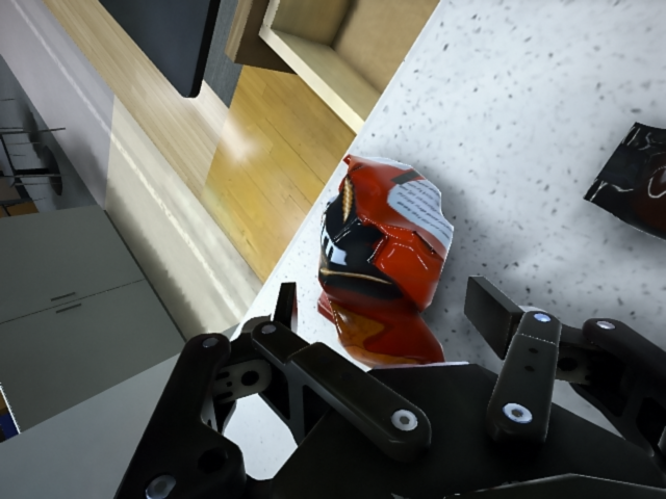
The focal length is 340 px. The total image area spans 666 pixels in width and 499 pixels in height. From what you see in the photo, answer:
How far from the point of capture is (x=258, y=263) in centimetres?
176.1

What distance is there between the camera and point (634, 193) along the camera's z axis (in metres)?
0.122

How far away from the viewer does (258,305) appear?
333mm

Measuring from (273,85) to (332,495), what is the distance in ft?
4.997

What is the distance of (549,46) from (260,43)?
280 millimetres

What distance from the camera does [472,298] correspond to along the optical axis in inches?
6.18

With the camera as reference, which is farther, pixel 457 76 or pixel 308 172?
pixel 308 172

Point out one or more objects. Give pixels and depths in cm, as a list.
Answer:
- red packet (394, 203): 15.6 cm

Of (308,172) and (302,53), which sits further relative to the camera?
(308,172)

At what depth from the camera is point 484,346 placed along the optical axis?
0.197 m

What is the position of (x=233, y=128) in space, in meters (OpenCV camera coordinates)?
(-0.475, -0.579, 1.609)

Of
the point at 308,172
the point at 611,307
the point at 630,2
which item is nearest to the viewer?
the point at 630,2

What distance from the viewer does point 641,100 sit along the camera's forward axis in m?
0.131

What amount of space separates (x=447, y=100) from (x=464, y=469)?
0.543 feet

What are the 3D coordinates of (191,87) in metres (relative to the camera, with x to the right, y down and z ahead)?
(-0.188, -0.216, 0.449)

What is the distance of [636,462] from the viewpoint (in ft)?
0.232

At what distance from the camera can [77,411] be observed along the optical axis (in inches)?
45.46

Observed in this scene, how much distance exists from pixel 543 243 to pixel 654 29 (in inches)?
3.52
